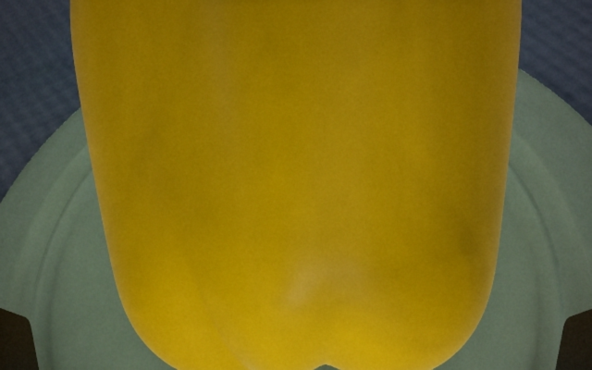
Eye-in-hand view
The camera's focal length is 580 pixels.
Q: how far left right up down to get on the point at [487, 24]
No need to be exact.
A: Right 3 cm and up 4 cm
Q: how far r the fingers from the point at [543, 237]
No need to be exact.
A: 8 cm
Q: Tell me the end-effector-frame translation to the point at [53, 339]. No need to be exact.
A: Left 6 cm, down 3 cm and forward 5 cm
